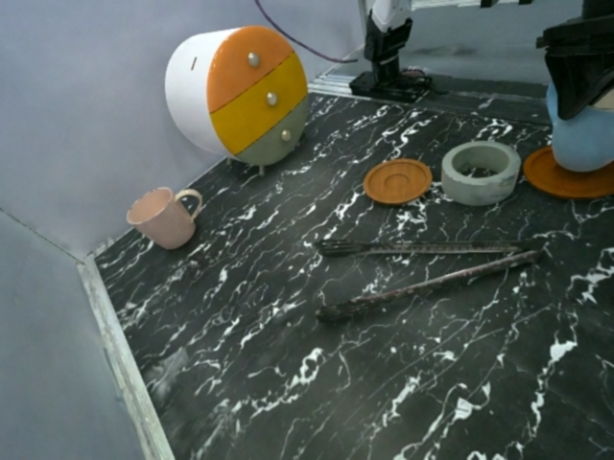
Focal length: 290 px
Please tell me the depth of the pink mug at (171, 230) as seen from the camera. (Unit: m) Format: JSON
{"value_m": 0.536}
Which of these is closer to the viewer: the surface at (456, 356) or the white cylinder at (236, 85)? Format: JSON
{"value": "surface at (456, 356)"}
Is the surface at (267, 392) farther from the camera than the surface at (260, 91)? Format: JSON
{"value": false}
Is the reddish brown wooden coaster at (401, 173) at less than 0.3 m from the camera? Format: JSON
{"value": false}
From the camera, how far is the surface at (333, 135)? (Unit: m) Format: JSON
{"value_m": 0.659}
How far is the surface at (187, 133) from me, looking through this camera? (Unit: m) Format: JSON
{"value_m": 0.605}
